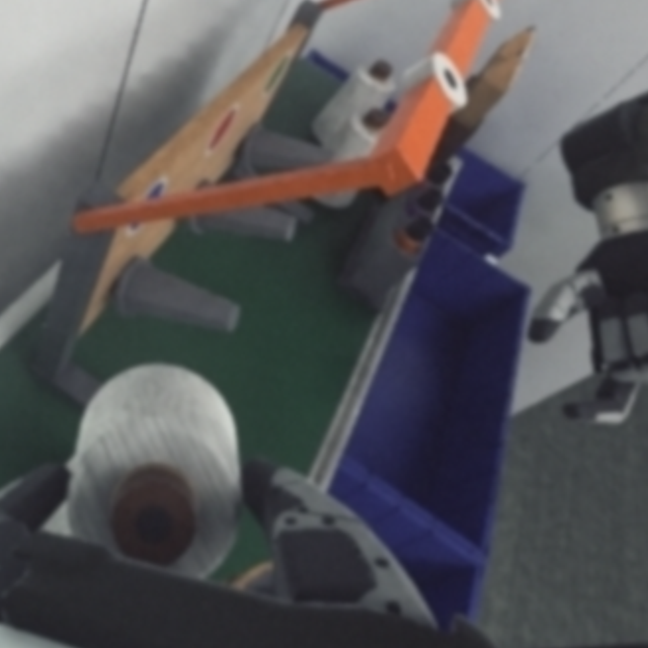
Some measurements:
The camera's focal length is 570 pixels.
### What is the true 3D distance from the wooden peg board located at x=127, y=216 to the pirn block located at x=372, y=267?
~42.8cm

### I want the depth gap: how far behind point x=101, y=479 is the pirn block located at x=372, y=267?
~51.5cm

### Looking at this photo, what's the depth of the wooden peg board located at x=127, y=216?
~27.8cm

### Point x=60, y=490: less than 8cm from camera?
no

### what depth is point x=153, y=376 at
~23.9cm

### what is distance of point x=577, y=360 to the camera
~142.9cm

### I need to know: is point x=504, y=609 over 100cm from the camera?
yes

